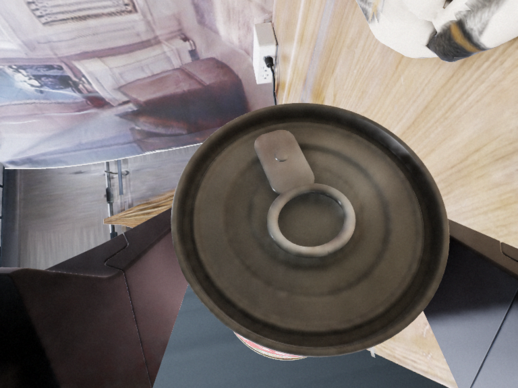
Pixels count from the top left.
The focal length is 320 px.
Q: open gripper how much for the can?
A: approx. 6.7 cm
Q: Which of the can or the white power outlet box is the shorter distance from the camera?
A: the can
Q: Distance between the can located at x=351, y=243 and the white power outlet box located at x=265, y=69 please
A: approx. 81.6 cm
